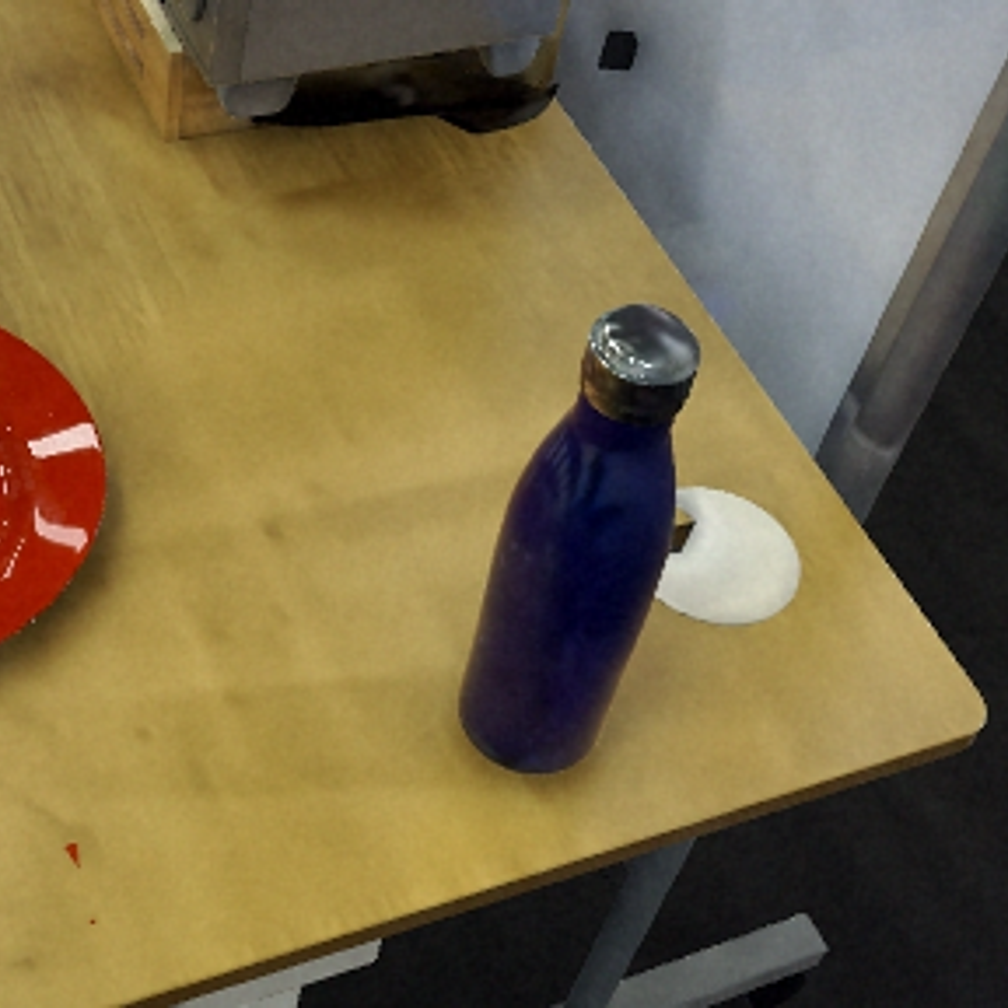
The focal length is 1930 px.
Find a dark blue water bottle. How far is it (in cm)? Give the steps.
Position in the image: (512, 708)
Edge pixels: (490, 564), (650, 612)
Size in the image = √((650 - 490)² + (612 - 564)²) = 167 px
Actual size ≈ 7.1 cm
Distance = focal length × actual size / size in the image = 1930 × 7.1 / 167 = 82.1 cm
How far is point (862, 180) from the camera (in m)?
1.092
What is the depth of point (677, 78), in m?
1.234
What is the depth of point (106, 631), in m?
0.923
